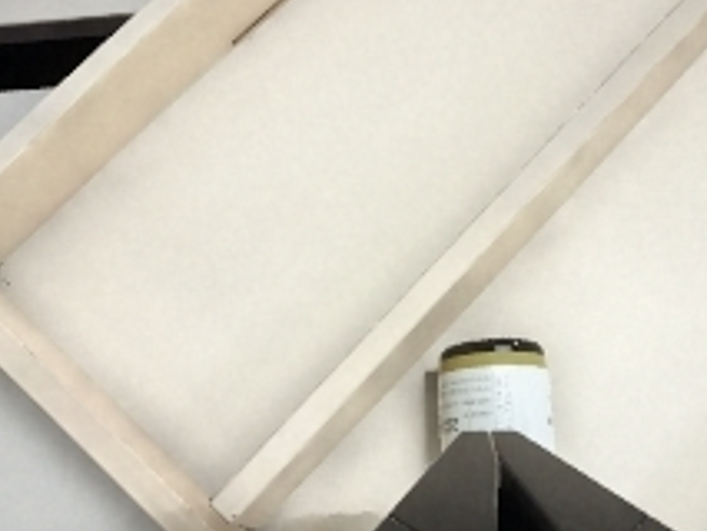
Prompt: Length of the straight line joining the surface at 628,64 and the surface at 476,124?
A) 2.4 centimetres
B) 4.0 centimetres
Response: B

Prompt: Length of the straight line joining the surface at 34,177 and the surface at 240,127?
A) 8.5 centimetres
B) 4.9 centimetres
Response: B

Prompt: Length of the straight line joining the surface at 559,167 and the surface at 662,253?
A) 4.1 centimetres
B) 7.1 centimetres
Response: A

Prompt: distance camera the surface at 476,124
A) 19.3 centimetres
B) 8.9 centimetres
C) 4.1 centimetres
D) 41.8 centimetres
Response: A

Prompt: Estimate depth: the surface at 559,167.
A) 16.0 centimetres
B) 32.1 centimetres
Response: A

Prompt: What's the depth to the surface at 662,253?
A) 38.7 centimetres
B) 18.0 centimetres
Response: B

